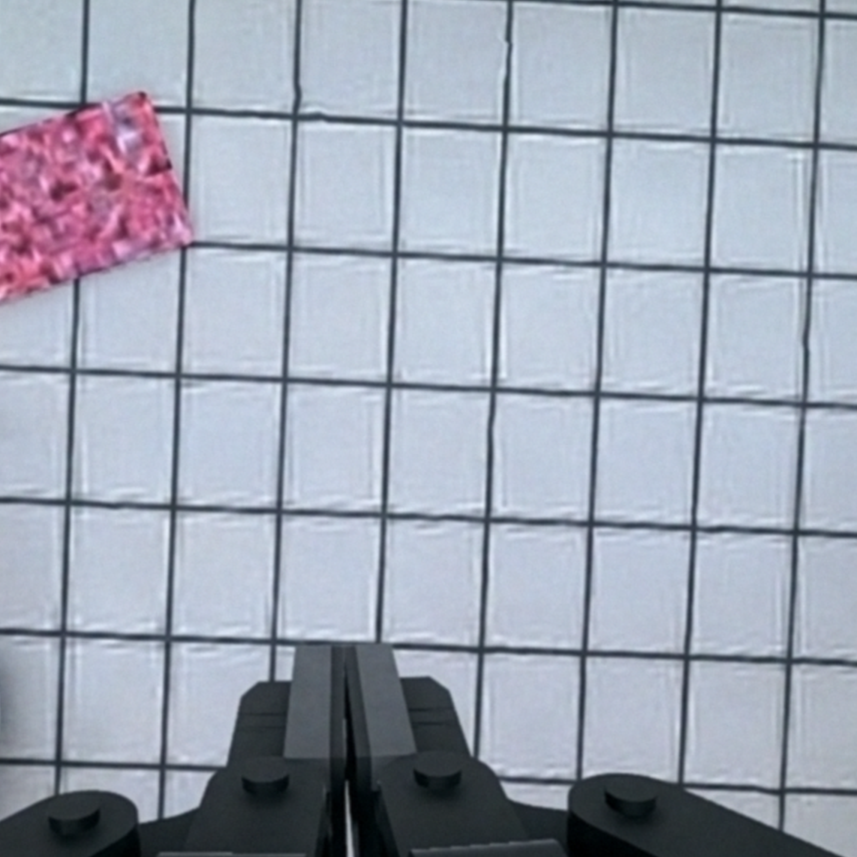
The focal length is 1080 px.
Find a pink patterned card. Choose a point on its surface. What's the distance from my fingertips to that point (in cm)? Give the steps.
Where the fingertips would meet: at (344, 730), depth ~ 14.8 cm
Pink patterned card: at (39, 188), depth ~ 38.4 cm
Forward = object depth - fingertip depth = 38.4 - 14.8 = 23.6 cm
Right of the fingertips ~ -10.6 cm
Down from the fingertips ~ -13.1 cm
Total distance = sqrt(forward**2 + right**2 + down**2) = sqrt(23.6**2 + (-10.6)**2 + (-13.1)**2) = 29.0 cm
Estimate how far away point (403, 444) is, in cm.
39.2
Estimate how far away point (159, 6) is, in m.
0.39
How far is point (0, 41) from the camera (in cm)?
38.6
